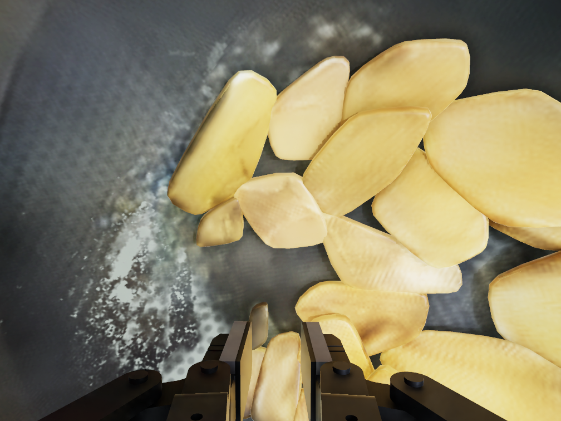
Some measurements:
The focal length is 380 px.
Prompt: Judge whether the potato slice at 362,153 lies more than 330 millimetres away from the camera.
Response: No.

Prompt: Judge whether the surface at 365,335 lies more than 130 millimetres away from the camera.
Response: Yes.

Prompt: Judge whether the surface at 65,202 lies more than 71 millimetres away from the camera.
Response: Yes.

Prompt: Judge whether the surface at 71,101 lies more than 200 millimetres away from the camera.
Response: No.

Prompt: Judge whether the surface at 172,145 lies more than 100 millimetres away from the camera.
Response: Yes.

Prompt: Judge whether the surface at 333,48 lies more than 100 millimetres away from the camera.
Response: Yes.

